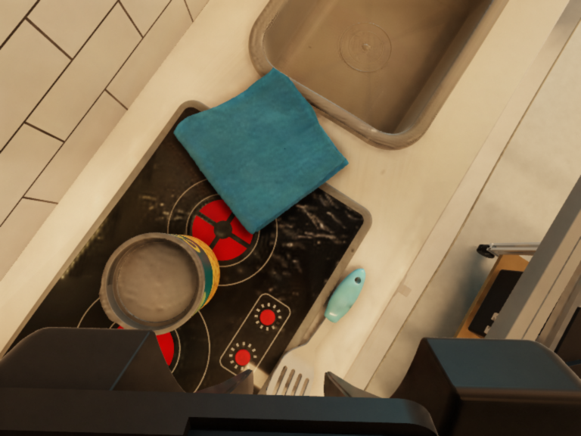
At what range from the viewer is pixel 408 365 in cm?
77.6

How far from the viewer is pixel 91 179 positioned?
266 mm

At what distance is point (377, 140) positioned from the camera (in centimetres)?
27.2

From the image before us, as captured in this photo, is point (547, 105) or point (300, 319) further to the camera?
point (547, 105)

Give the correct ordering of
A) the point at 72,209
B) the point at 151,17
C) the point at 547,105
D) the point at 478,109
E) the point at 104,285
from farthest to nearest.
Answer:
1. the point at 547,105
2. the point at 478,109
3. the point at 72,209
4. the point at 151,17
5. the point at 104,285

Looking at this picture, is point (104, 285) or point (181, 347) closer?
point (104, 285)

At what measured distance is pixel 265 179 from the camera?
25.9cm

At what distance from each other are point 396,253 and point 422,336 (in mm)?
627

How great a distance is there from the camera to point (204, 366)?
0.25 m

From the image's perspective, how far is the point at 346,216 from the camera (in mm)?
266

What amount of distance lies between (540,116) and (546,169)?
5.68 inches

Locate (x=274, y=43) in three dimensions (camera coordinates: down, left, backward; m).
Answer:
(-0.172, 0.015, -0.309)

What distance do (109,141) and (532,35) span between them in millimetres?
396

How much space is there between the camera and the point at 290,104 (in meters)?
0.27

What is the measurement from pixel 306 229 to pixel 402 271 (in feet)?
0.30

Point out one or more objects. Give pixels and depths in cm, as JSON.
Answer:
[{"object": "spatula", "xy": [302, 362], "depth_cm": 25.2}, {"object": "blue folded cloth", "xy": [240, 153], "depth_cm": 26.0}]

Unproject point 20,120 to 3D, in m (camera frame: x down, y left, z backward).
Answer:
(-0.060, 0.167, -0.193)

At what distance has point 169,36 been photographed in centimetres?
26.7
